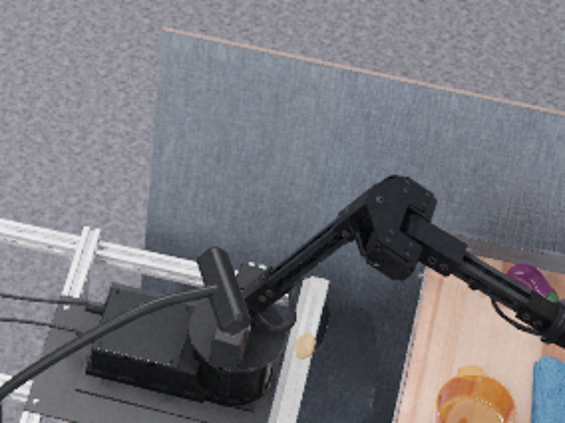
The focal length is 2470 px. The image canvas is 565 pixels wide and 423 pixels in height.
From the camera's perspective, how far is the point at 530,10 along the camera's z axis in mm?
3948

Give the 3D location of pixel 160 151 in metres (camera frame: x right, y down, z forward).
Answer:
(-0.142, -0.069, 2.868)

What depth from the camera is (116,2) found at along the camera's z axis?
3.88m

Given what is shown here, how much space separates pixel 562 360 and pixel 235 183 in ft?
1.41

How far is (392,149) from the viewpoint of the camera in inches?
109.59

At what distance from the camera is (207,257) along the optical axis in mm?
2353

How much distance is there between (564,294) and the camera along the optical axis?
2.84 m

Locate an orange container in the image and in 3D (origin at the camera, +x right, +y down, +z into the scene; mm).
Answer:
(466, 420), at (200, 228, 2714)

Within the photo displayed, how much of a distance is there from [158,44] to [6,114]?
27.5 cm

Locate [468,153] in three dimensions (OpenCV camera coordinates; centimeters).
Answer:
(20.7, -6.4, 276.3)

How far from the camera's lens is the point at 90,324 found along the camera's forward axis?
8.996 feet

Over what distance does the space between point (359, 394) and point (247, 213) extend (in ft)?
1.17

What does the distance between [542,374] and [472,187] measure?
226 mm

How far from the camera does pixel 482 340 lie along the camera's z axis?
2.79 metres

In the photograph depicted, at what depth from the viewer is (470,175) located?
109.88 inches
